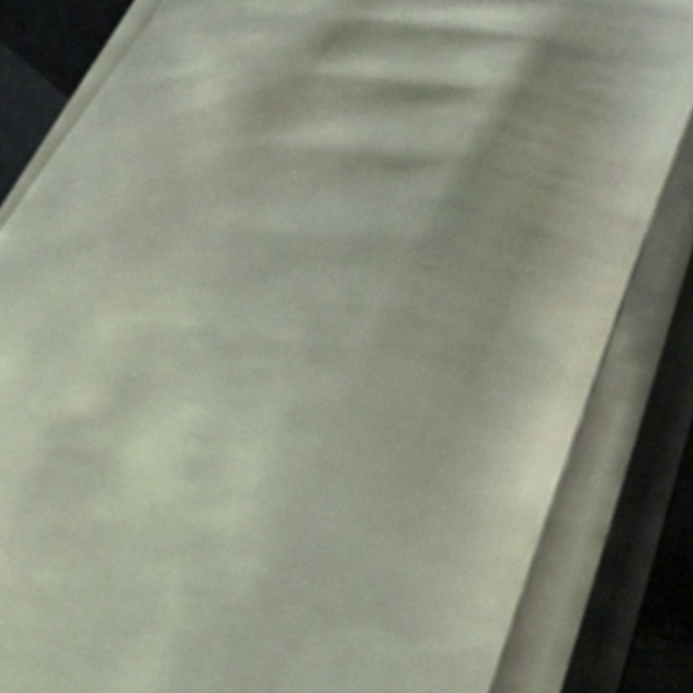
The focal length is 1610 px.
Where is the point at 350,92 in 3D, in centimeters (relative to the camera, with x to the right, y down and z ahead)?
(0.0, -2.2, 14.0)

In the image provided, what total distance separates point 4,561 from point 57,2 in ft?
0.732

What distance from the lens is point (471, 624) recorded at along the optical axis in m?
0.097

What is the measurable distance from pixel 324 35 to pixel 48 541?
0.063 m

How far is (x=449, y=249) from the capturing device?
0.390 ft

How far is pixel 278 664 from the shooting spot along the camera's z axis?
95mm

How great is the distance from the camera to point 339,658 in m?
0.095

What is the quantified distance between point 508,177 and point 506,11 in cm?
3.4

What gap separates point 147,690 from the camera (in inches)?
3.77

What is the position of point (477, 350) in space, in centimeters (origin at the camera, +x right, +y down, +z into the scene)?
(0.9, 0.0, 11.1)

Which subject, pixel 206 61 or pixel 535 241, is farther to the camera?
pixel 206 61

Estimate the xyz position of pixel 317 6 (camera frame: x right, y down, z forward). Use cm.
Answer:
(-0.3, -3.3, 15.6)

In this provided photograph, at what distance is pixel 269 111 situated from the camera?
0.455 feet

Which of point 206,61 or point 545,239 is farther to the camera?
point 206,61

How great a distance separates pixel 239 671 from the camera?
3.74 inches

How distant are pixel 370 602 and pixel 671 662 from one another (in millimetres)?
33

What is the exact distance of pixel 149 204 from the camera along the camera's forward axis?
133mm

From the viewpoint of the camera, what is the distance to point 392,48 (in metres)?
0.147

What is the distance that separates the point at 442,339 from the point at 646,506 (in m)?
0.028

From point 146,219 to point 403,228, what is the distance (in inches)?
0.89
